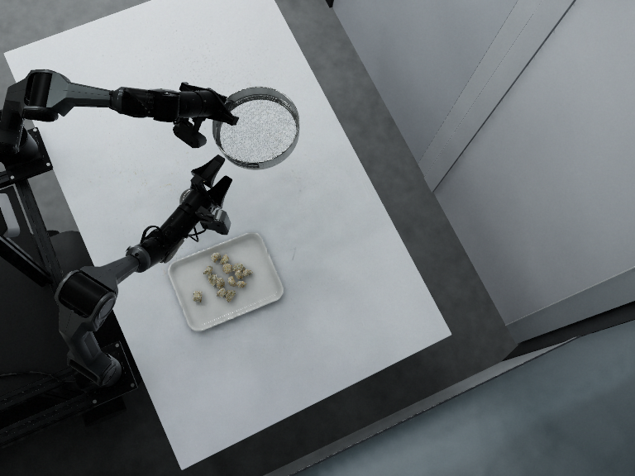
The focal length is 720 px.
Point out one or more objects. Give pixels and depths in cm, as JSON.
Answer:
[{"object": "white tray", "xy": [264, 288], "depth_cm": 184.1}, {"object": "silver metal sieve", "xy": [267, 91], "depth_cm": 170.9}]

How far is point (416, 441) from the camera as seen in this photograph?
1.278 meters

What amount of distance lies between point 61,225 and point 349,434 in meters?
1.274

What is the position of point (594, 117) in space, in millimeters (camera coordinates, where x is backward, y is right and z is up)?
(-1671, 646, 280)

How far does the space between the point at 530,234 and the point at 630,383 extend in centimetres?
140.1

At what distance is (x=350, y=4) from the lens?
2.763m

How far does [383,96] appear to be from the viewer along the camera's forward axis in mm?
2839

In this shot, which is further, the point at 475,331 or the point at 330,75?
the point at 330,75

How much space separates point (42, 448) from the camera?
2390mm

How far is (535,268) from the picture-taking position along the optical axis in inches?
88.68

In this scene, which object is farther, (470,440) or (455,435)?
(455,435)

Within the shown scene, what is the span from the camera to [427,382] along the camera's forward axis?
2569 millimetres

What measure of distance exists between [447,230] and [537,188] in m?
0.712

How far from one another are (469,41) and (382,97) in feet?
2.687

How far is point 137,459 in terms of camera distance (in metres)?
2.408

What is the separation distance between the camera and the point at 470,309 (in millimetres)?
2657

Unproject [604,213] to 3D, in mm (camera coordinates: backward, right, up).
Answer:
(-1791, 718, 61)

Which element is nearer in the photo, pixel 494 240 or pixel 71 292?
pixel 71 292
